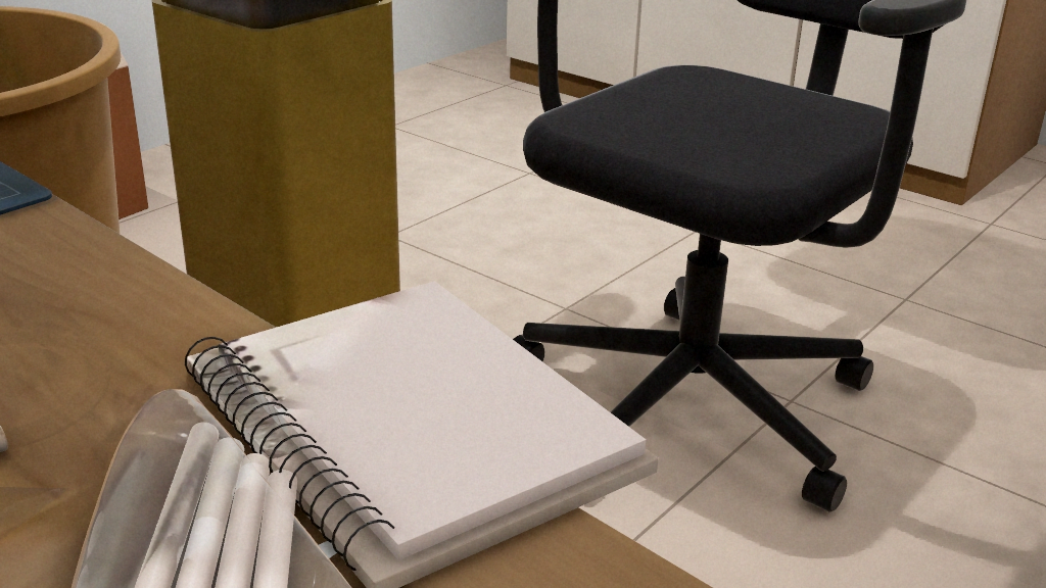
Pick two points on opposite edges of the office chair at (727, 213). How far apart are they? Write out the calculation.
True span: about 43.7 cm
Edge pixels: (527, 164), (859, 246)
Span in the image = sqrt((859 - 527)^2 + (246 - 164)^2) = 342 px
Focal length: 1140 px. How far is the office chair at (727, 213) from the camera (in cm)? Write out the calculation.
Depth = focal length * true span / span in the image = 1140 * 43.7 / 342 = 145.7 cm
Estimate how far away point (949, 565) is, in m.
1.484
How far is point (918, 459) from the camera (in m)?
1.684
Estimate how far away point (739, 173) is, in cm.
139.3
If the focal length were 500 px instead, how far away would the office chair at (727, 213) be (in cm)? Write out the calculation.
Depth = focal length * true span / span in the image = 500 * 43.7 / 342 = 63.9 cm
